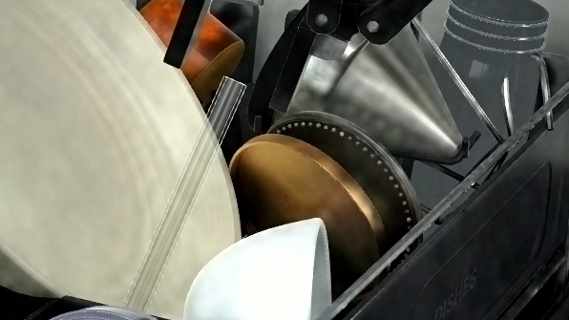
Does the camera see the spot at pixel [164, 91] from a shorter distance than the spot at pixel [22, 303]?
no

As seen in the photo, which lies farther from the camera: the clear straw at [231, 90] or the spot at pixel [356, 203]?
the spot at pixel [356, 203]

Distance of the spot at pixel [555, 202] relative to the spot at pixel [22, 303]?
383 millimeters

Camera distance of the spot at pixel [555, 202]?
1227 millimeters

